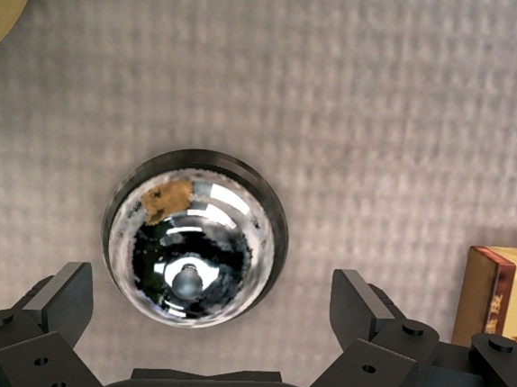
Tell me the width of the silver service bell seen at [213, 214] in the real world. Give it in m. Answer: 0.075 meters wide.
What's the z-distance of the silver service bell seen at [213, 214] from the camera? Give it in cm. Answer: Estimated at 14.9 centimeters.
